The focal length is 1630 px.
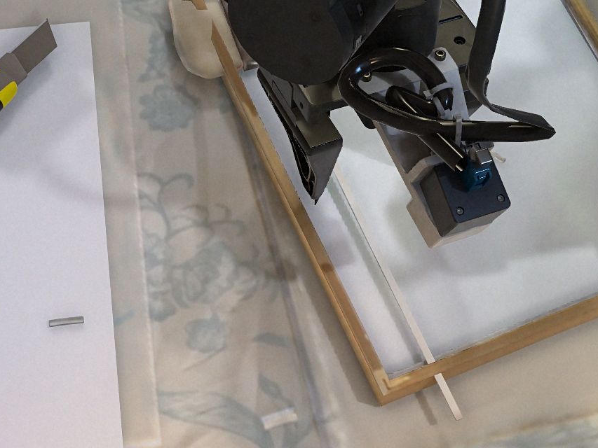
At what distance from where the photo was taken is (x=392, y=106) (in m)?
0.743

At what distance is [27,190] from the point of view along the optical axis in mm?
889

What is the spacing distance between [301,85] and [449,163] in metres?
0.092

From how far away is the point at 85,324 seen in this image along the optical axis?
853 millimetres

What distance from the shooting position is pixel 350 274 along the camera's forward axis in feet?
2.830

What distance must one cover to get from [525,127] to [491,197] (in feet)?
0.121

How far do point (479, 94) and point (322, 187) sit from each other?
8.02 inches

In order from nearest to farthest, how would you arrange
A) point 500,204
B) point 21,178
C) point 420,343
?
point 500,204
point 420,343
point 21,178

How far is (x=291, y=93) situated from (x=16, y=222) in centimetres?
18.7

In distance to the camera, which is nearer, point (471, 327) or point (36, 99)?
point (471, 327)

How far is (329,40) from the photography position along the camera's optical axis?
0.673 meters

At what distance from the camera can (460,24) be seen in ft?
2.665

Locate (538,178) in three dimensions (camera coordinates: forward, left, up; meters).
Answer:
(0.892, -0.132, 0.025)

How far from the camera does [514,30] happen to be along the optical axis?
0.937 metres

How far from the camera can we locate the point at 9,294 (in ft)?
2.821

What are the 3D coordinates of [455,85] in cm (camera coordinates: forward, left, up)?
(78.2, -7.5, 6.7)

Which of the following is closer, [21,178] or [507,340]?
[507,340]
